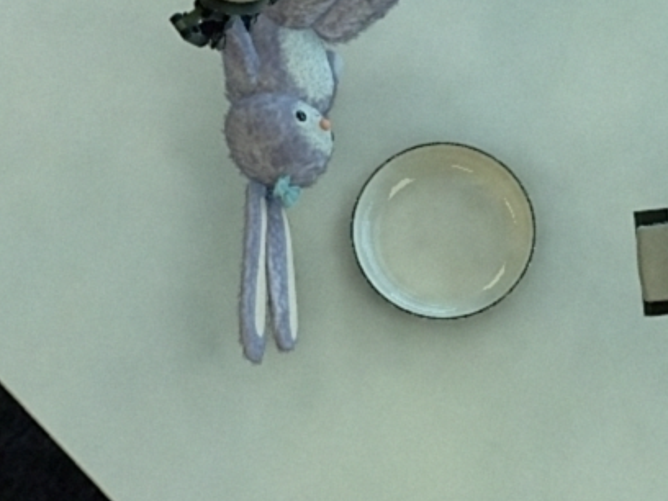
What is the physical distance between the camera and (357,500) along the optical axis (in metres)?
3.065

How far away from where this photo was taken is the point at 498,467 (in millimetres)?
3071

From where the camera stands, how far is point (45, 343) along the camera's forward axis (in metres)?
3.113

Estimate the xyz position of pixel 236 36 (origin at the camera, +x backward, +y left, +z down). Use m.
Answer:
(-3.024, 0.092, -0.203)

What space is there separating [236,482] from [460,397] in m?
0.232

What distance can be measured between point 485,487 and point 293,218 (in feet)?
1.075

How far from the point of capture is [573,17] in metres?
3.196

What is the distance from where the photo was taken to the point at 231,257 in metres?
3.133

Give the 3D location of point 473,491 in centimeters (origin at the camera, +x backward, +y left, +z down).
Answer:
(-306.5, -13.5, 23.2)

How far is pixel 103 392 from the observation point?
3099 millimetres

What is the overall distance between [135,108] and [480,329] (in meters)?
0.411

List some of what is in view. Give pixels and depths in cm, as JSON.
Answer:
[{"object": "purple rabbit doll", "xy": [269, 141], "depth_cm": 301.5}, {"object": "white plate", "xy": [449, 223], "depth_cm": 313.2}]

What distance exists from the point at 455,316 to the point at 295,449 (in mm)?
201

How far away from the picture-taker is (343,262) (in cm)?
313.0

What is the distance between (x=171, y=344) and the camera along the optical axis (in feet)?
10.205
